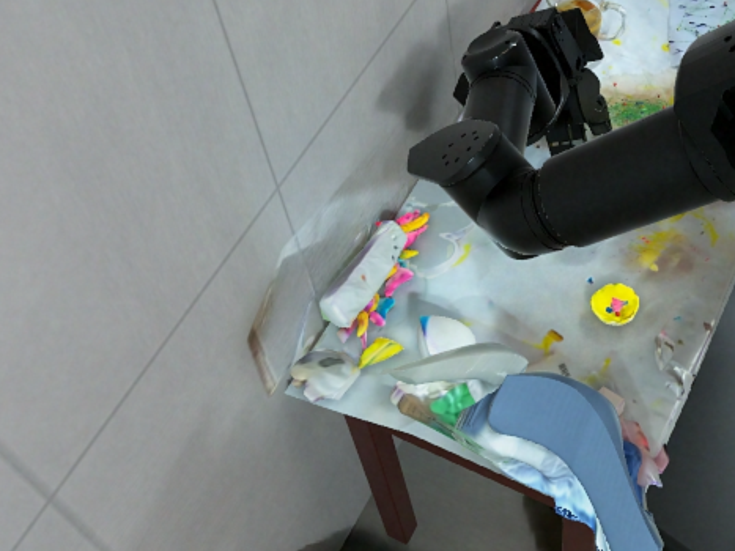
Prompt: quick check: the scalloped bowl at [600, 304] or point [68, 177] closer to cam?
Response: point [68, 177]

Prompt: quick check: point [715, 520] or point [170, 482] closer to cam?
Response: point [170, 482]

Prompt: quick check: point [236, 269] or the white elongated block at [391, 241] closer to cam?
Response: point [236, 269]

